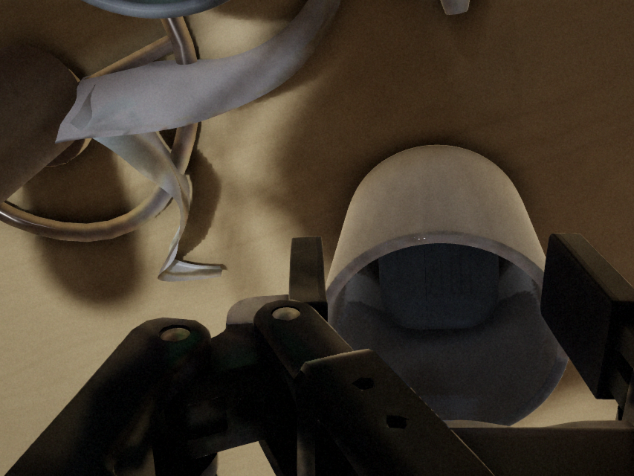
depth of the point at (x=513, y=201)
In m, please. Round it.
0.24m.
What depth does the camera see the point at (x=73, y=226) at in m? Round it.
0.30m.
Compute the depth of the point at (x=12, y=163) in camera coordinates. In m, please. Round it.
0.22m.
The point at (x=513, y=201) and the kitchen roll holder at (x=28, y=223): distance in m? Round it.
0.20m.
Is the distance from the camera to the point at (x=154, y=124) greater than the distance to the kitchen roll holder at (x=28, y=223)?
No.
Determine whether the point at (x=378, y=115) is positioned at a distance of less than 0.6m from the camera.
Yes.
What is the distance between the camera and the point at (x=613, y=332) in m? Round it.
0.13m.
